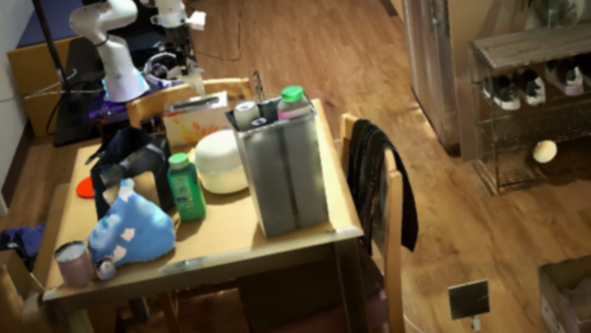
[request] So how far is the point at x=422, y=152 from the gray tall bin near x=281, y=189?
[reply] 2.0 meters
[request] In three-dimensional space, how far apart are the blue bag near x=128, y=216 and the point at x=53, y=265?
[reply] 0.3 meters
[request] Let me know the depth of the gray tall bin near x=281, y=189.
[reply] 2.4 meters
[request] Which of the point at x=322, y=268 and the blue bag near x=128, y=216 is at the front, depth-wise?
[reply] the blue bag near x=128, y=216
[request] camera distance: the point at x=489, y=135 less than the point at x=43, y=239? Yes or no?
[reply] no
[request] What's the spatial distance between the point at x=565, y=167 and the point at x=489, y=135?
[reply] 0.4 meters
